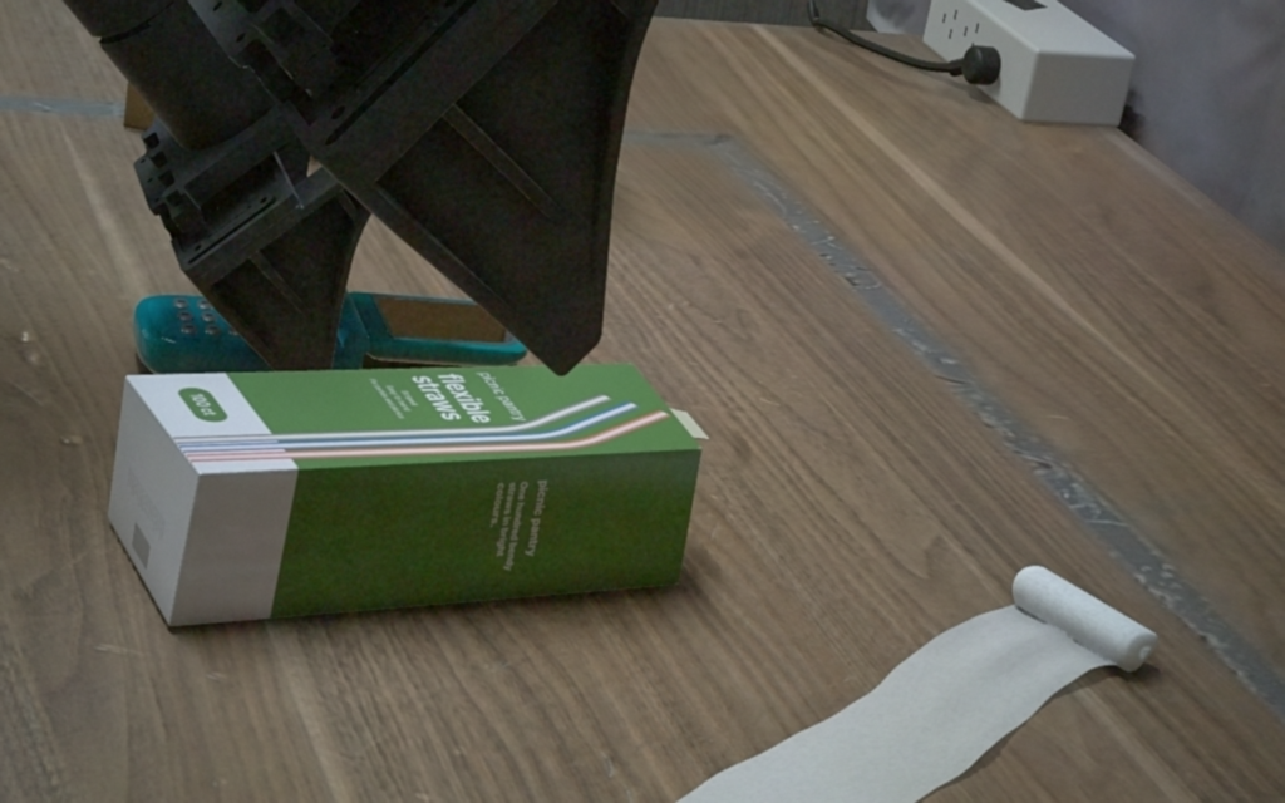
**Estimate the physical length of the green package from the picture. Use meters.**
~0.202 m

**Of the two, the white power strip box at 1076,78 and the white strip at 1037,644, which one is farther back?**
the white power strip box

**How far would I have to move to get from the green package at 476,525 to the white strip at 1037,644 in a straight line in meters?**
~0.209 m

